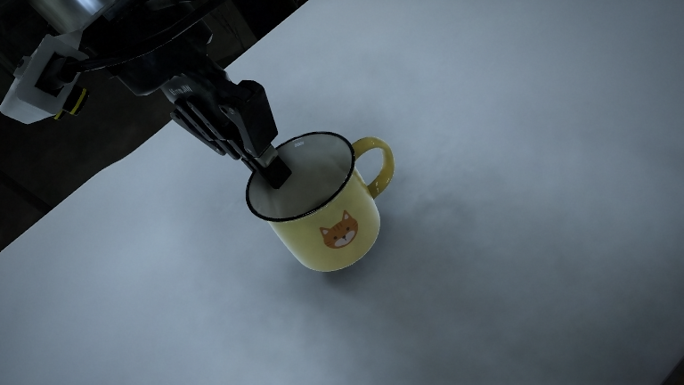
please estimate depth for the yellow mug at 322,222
approximately 0.358 m
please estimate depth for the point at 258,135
approximately 0.348 m
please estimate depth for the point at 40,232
approximately 0.768 m
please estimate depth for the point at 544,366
approximately 0.302 m
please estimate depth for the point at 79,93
approximately 0.279 m
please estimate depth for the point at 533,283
approximately 0.341 m
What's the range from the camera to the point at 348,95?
approximately 0.619 m
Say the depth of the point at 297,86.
approximately 0.700 m
